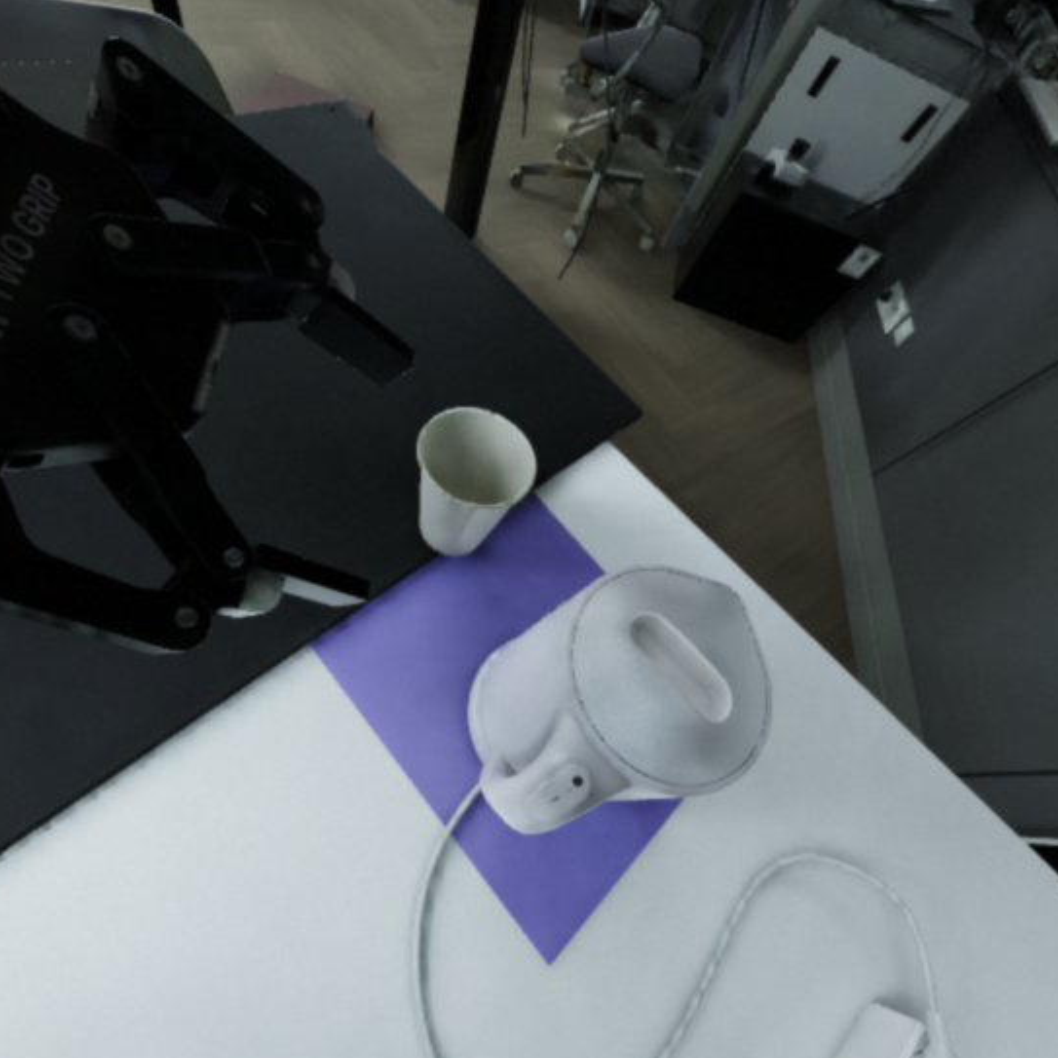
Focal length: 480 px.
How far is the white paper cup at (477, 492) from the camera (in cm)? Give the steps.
Physical span ≈ 10.8 cm
Edges: (473, 407), (480, 543)
Span in pixels = √((480 − 473)² + (543 − 407)²) = 136 px
Depth = focal length × physical span / span in pixels = 480 × 10.8 / 136 = 38.1 cm
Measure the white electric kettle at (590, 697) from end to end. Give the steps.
Physical span ≈ 18.3 cm
Edges: (481, 722), (763, 658)
Span in pixels = √((763 − 481)² + (722 − 658)²) = 289 px
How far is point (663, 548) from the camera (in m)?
0.51
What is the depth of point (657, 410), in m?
1.67
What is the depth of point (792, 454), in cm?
174.2
